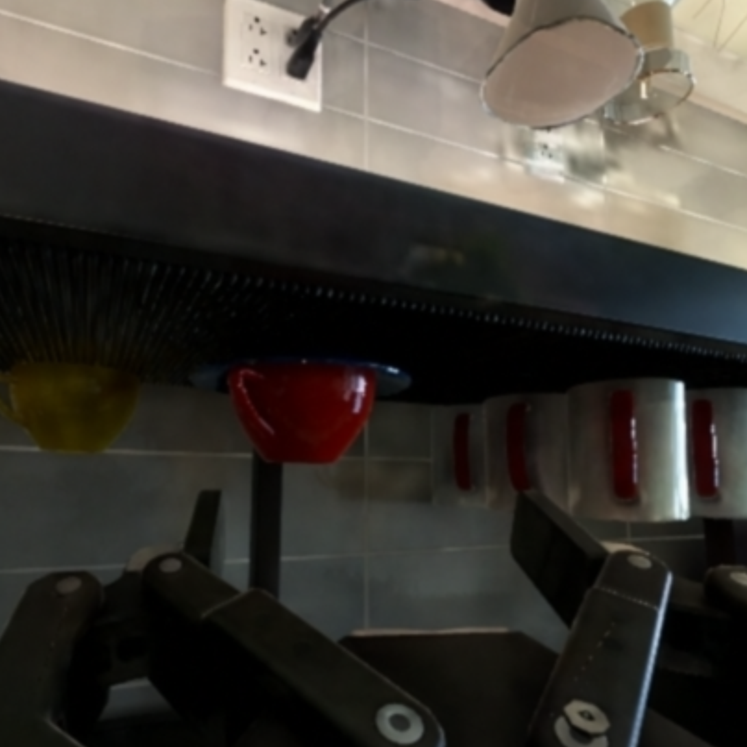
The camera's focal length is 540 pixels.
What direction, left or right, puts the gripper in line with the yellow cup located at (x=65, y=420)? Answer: Left, that's it.
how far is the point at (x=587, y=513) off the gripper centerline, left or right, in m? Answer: 0.211 m right, approximately.
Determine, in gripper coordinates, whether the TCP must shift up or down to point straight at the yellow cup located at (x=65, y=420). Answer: Move down.
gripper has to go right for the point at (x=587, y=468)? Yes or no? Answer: Yes.
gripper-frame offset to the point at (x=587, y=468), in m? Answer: The gripper should go 0.213 m right, 0.086 m down and 0.221 m forward.
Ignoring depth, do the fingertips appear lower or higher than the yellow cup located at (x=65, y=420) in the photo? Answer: The fingertips are lower in the photo.
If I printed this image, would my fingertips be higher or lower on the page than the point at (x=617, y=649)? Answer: In the image, the fingertips appear higher than the point at (x=617, y=649).
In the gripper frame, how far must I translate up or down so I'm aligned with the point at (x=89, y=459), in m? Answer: Move the gripper 0.106 m down.
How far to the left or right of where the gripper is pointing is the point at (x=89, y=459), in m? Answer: Best guess: 0.200 m left.
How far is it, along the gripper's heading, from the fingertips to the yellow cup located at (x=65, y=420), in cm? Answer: That'd be 22.1 cm.
